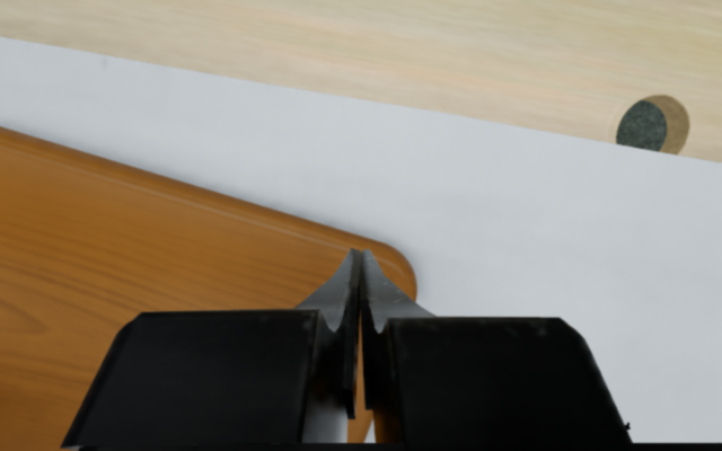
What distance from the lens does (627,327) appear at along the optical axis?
0.216m

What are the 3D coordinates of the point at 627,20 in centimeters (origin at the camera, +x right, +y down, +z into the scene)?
(17.0, -13.1, 19.7)

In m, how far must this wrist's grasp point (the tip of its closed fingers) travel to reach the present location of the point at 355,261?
0.020

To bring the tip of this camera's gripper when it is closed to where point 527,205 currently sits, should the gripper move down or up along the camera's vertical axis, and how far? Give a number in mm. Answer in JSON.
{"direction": "up", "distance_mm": 23}

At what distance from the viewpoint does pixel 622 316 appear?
0.702 ft

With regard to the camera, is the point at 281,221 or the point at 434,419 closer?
the point at 434,419

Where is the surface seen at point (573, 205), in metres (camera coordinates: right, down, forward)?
(0.137, -0.013, 0.199)

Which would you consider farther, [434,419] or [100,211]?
[100,211]

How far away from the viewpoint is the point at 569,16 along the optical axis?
19.6cm

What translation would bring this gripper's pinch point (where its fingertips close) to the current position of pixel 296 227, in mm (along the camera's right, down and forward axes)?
(-39, -9, 47)

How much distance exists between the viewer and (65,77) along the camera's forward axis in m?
0.185

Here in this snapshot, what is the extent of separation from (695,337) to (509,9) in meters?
0.259

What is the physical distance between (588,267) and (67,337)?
1.137 feet

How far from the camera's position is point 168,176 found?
0.196 meters

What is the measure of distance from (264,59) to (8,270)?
20.7 centimetres

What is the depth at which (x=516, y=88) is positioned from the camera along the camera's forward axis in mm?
205

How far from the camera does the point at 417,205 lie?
199mm

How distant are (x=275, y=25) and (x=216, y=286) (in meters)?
0.171

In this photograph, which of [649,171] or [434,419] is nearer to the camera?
[434,419]

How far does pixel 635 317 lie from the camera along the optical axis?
214mm

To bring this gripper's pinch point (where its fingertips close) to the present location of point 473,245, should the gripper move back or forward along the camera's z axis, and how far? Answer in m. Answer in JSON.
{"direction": "forward", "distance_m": 0.063}

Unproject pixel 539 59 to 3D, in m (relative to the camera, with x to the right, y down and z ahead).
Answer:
(0.117, -0.109, 0.202)

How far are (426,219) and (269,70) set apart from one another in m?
0.143

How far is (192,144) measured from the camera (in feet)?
0.632

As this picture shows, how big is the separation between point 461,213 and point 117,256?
21.7cm
